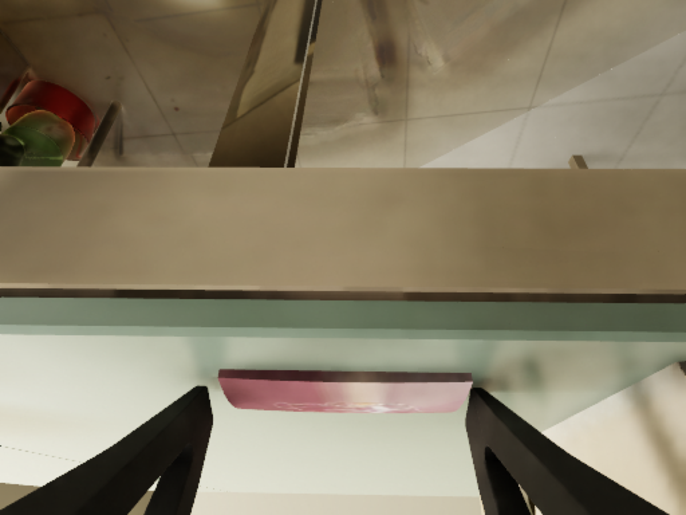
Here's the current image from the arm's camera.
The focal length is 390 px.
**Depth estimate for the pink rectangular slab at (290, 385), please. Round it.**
4in.

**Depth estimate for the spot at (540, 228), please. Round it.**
4in.

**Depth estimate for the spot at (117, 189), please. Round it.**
4in.

